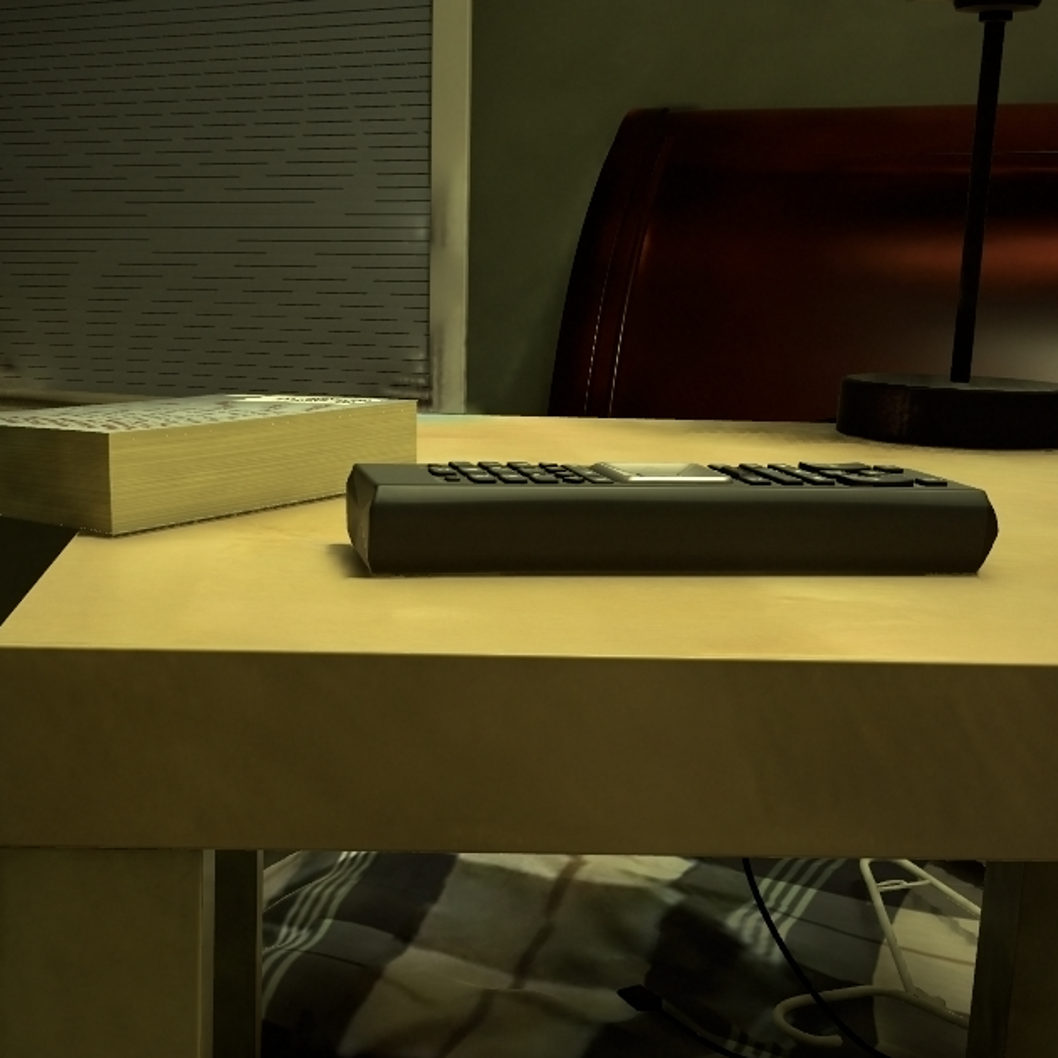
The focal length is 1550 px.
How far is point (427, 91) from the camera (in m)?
2.44
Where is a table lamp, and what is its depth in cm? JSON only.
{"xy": [988, 420], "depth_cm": 77.3}
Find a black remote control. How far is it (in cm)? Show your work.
Location: (457, 536)
Edge pixels: (346, 518), (995, 516)
Apparent size = sqrt((995 - 346)^2 + (518 - 516)^2) = 649 px
True size ≈ 19.2 cm
Distance = focal length * true size / apparent size = 1550 * 19.2 / 649 = 45.9 cm
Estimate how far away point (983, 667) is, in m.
0.36
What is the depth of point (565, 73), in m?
2.34
